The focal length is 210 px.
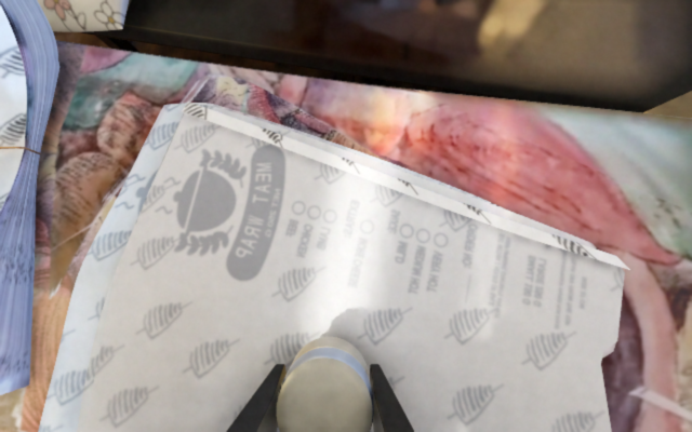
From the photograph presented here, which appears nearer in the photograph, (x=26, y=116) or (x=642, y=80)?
(x=26, y=116)

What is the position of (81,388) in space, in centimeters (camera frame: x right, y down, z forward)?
(-14.4, 9.4, 11.3)

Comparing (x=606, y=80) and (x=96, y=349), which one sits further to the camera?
(x=606, y=80)

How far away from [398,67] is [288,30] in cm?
34.0

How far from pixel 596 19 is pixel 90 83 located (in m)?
1.096

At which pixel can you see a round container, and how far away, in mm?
[335,342], 97 mm

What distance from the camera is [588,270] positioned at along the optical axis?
11.1 cm

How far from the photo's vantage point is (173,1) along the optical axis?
2.049 feet

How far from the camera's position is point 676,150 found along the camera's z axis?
0.135 metres

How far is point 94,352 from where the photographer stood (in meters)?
0.113

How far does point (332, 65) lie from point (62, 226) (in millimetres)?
672

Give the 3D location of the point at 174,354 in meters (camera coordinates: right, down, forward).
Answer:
(-0.091, 0.074, 0.110)

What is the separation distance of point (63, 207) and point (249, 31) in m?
0.712

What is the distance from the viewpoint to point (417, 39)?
587 millimetres

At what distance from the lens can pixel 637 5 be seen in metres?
0.585

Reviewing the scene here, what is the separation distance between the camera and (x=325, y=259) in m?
0.115

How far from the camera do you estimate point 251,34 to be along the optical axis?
0.603 m

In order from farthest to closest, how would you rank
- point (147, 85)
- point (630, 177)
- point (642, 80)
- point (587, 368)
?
point (642, 80) → point (147, 85) → point (630, 177) → point (587, 368)
